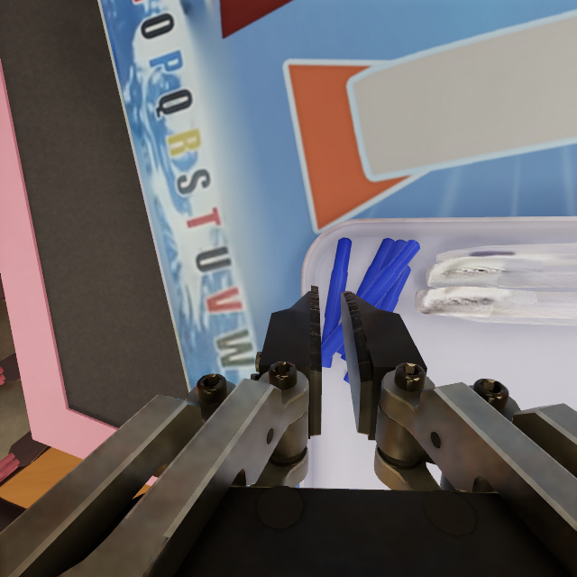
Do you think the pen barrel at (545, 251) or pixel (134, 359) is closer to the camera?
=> The pen barrel at (545, 251).
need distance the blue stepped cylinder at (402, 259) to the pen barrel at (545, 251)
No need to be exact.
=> About 5 centimeters.
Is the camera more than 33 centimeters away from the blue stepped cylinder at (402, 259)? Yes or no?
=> No.
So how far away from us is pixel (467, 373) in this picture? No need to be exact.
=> About 15 centimeters.
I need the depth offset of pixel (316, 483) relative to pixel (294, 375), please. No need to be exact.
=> About 9 centimeters.
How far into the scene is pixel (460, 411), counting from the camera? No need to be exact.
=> About 5 centimeters.
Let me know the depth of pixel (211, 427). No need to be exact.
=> About 5 centimeters.
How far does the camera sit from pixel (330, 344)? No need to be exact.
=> About 15 centimeters.
